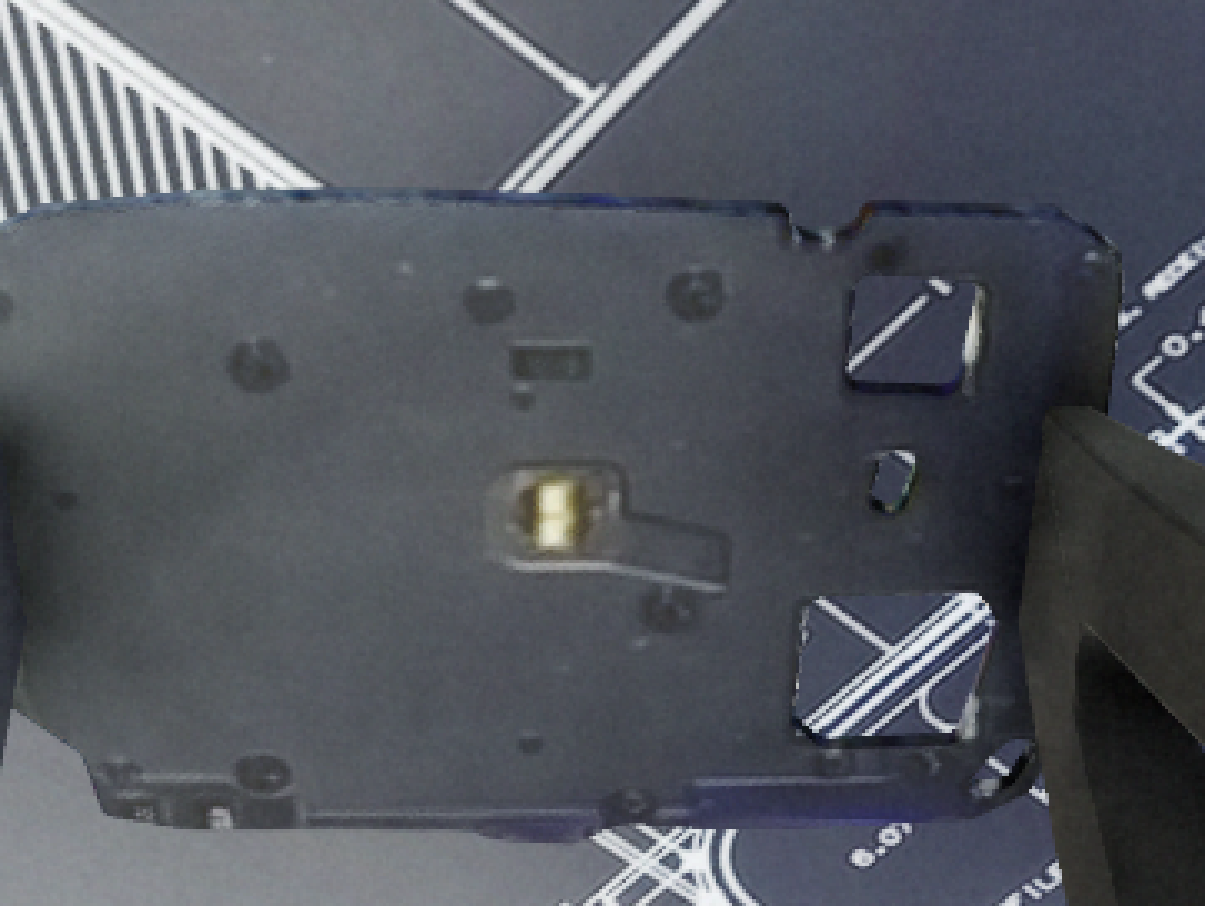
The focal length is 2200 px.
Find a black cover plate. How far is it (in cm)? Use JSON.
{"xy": [391, 474], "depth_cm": 13.0}
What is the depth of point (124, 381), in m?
0.127
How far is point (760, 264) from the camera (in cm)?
12.3
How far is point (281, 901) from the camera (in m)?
0.198
